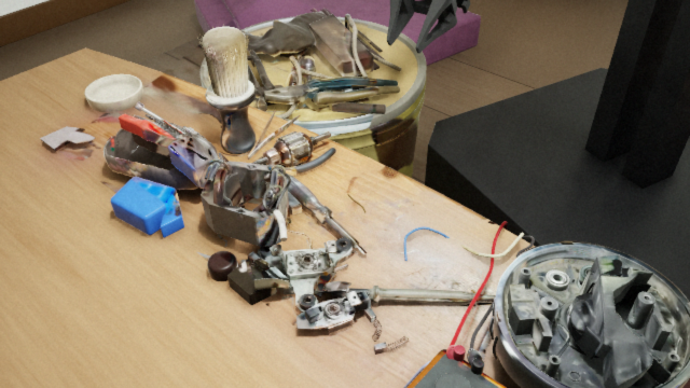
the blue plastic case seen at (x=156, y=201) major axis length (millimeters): 78
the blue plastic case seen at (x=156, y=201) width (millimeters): 55
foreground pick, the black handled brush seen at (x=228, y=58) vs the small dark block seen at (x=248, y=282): small dark block
